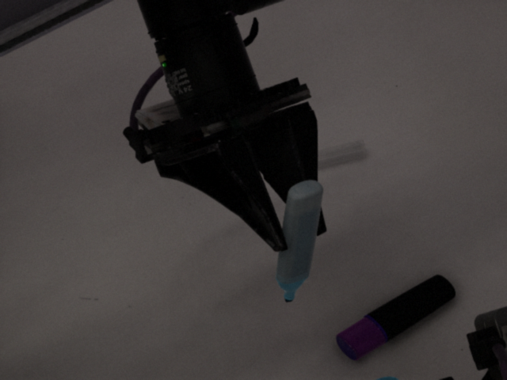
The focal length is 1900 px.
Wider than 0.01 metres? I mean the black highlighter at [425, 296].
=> Yes
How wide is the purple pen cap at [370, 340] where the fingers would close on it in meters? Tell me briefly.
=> Looks like 0.03 metres.
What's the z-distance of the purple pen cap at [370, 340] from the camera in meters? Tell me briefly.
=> Roughly 1.46 metres from the viewpoint.
